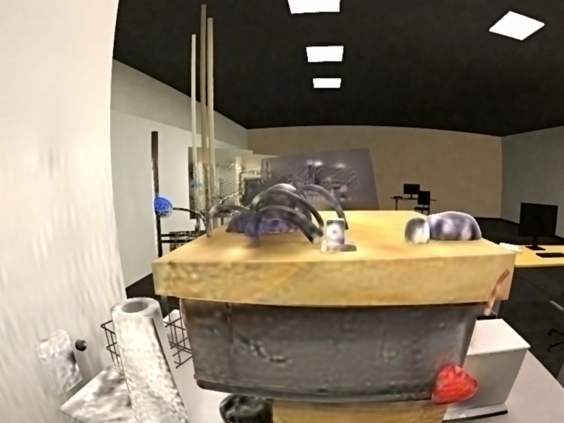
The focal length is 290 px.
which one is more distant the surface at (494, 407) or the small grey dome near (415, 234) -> the surface at (494, 407)
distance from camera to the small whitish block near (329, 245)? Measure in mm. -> around 239 millimeters
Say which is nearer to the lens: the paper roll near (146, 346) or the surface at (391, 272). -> the surface at (391, 272)
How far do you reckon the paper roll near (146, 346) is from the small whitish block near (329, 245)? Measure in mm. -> around 241 millimeters
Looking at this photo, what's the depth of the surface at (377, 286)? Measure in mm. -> around 213 millimeters
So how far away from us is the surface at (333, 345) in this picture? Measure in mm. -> around 236 millimeters
